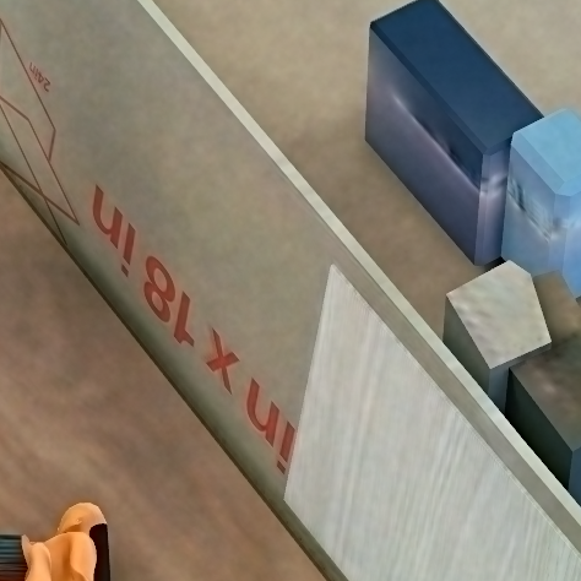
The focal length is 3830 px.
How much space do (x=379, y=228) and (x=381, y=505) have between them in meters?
0.11

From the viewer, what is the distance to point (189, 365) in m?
1.55

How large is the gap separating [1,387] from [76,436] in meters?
0.04

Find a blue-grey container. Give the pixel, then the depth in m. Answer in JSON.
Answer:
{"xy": [541, 239], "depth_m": 1.433}

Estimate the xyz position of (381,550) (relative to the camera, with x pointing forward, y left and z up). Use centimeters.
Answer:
(145.5, -3.5, -9.9)

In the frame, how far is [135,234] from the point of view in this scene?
5.069 feet

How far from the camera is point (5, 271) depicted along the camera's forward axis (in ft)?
5.22

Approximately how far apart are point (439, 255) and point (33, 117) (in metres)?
0.21

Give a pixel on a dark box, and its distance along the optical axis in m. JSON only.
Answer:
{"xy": [443, 103], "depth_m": 1.434}

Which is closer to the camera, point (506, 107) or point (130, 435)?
point (506, 107)

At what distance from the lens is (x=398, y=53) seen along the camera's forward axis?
4.753 feet

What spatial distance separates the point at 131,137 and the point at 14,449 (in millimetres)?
135

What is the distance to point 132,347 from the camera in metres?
1.57

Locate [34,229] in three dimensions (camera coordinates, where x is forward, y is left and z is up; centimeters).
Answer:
(160.5, 10.7, 2.5)

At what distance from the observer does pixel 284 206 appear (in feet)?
4.66

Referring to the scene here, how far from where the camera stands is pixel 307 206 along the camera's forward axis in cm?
140.6

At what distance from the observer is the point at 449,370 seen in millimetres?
1358

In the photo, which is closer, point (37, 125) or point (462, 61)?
point (462, 61)
